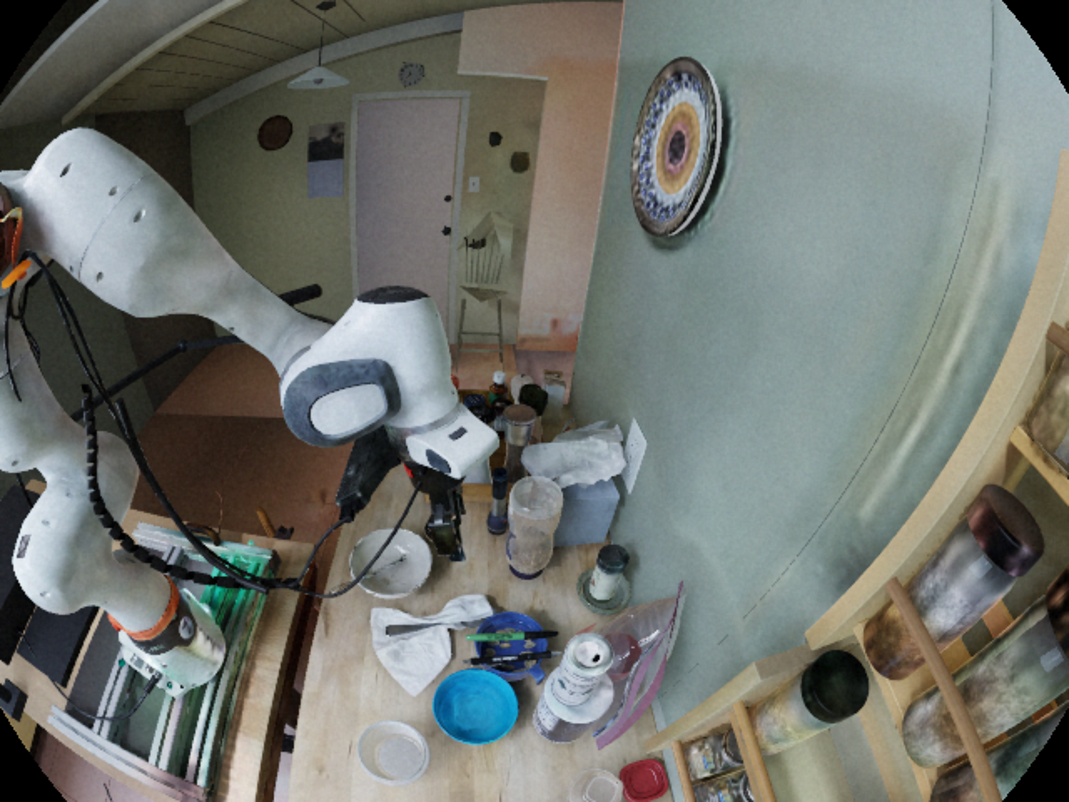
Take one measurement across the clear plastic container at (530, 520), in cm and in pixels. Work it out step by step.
Actual size ≈ 7.1 cm
Edges: (509, 523), (556, 527)
Apparent size = √((556 − 509)² + (527 − 523)²) = 47 px
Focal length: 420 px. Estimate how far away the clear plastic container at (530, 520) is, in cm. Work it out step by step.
Distance = focal length × actual size ÷ apparent size = 420 × 7.1 ÷ 47 = 63.4 cm
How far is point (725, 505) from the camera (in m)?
0.428
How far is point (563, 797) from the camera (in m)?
0.390
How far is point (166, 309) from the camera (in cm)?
25.6
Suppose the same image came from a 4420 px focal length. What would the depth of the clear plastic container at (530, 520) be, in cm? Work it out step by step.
Distance = focal length × actual size ÷ apparent size = 4420 × 7.1 ÷ 47 = 667.7 cm
